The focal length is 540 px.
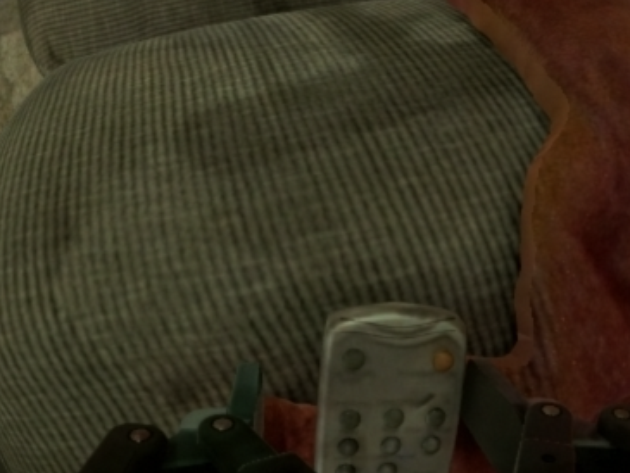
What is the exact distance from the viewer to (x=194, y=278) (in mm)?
176

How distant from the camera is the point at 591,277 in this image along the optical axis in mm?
162

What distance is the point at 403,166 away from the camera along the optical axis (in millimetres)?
195

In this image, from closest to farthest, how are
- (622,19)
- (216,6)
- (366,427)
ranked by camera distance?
1. (366,427)
2. (622,19)
3. (216,6)

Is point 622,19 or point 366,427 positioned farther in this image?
point 622,19

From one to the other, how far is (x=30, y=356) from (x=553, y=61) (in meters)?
0.224

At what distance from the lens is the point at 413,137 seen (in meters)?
0.204

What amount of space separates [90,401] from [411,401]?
0.115m

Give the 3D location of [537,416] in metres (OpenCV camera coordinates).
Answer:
(0.054, 0.043, 0.117)

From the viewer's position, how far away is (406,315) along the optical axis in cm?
15.9

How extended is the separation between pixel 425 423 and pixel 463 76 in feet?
0.493

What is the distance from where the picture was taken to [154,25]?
400 millimetres

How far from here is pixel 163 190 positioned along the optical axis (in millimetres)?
192

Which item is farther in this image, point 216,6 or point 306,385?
point 216,6

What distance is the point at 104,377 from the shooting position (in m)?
0.177

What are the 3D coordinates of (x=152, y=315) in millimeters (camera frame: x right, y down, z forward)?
(-55, 27, 174)

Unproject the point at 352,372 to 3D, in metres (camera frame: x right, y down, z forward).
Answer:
(0.012, 0.041, 0.159)

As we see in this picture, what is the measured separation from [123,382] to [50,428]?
0.040 metres

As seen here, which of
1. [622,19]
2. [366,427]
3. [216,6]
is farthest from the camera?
[216,6]

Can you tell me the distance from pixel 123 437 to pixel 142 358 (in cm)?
7.4

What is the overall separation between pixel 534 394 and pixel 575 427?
51 millimetres

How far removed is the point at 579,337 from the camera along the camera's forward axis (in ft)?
0.534
